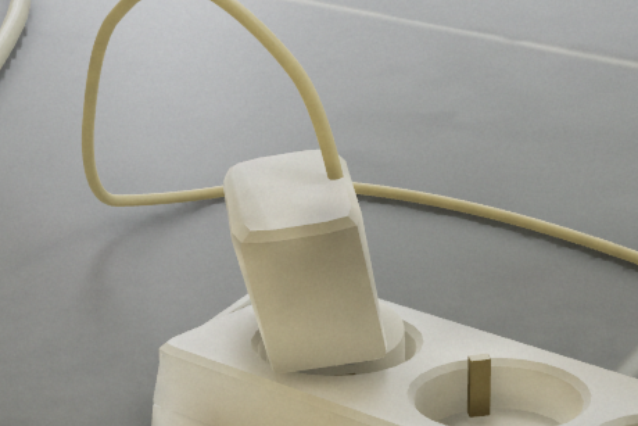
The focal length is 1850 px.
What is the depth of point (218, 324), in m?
0.469
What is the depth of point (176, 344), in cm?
45.8
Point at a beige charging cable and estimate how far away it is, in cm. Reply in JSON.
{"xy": [268, 43], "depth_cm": 43.9}
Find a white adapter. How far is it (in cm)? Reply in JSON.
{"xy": [330, 276], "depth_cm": 42.4}
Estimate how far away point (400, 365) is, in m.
0.445
